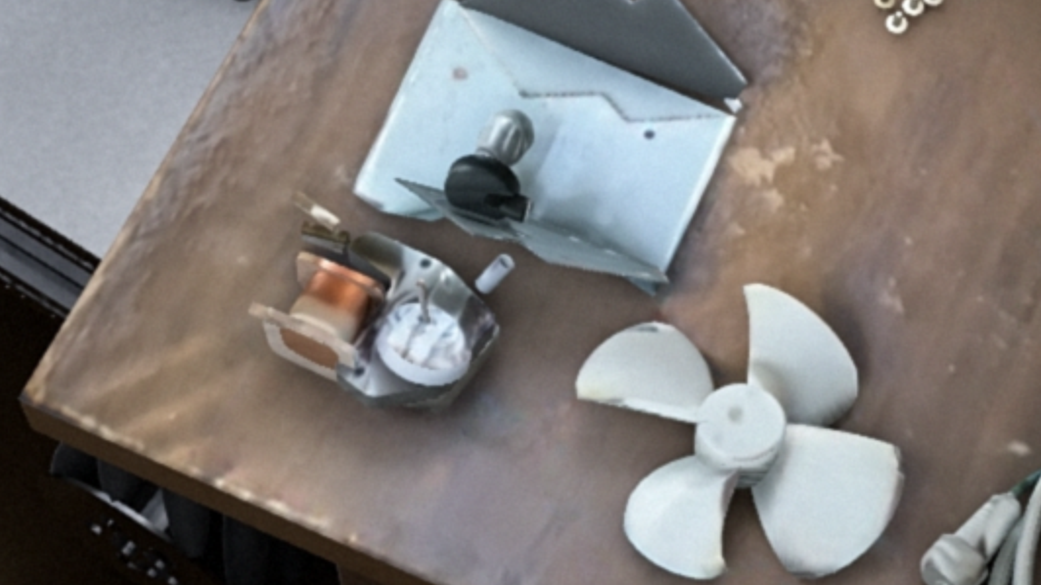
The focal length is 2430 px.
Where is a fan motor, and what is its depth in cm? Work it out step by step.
Position in the image: (392, 347)
Endpoints: (338, 384), (406, 246)
Size in the image = √((406 - 338)² + (384 - 246)²) = 154 px
Actual size ≈ 5.9 cm
Depth = focal length · actual size / size in the image = 2430 · 5.9 / 154 = 93.1 cm
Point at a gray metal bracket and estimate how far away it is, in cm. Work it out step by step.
Position in the image: (482, 137)
Endpoints: (416, 49), (712, 174)
Size in the image = √((712 - 416)² + (174 - 49)²) = 321 px
Actual size ≈ 13.1 cm
Depth = focal length · actual size / size in the image = 2430 · 13.1 / 321 = 99.2 cm
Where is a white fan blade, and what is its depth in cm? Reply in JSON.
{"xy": [824, 476], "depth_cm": 88.7}
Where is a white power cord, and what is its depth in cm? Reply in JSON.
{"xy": [971, 554], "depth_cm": 87.4}
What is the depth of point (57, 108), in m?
1.479
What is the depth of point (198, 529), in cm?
150.0
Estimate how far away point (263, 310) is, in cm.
89.1
